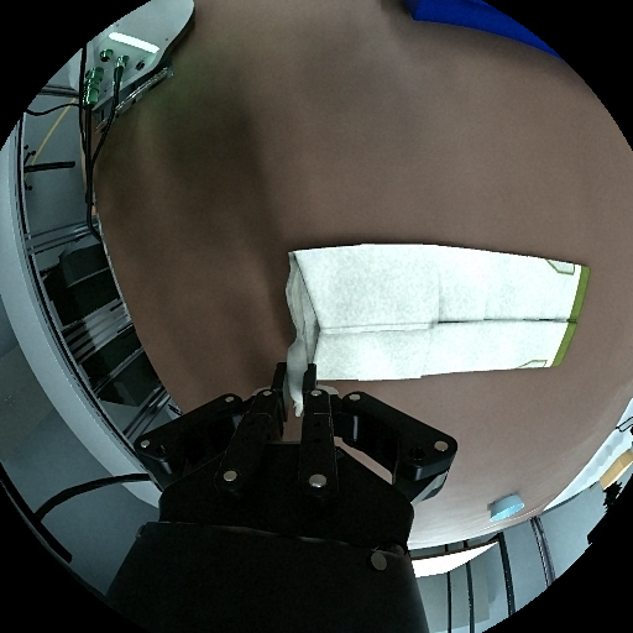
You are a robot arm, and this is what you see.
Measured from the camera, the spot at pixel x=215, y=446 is 0.11 m away.
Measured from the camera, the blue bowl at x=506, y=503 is 0.42 m away.
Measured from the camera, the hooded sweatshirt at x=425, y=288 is 0.22 m away.
